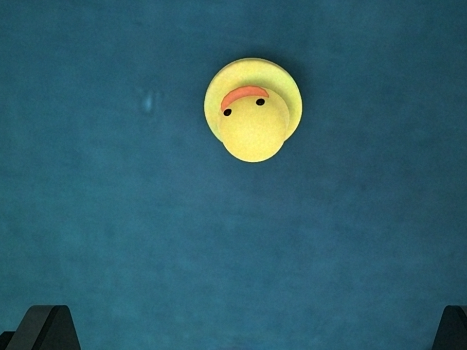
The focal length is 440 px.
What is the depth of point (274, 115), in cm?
19.2
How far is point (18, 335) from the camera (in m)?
0.089
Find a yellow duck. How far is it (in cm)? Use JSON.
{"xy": [241, 110], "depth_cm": 19.1}
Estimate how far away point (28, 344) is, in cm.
8.7
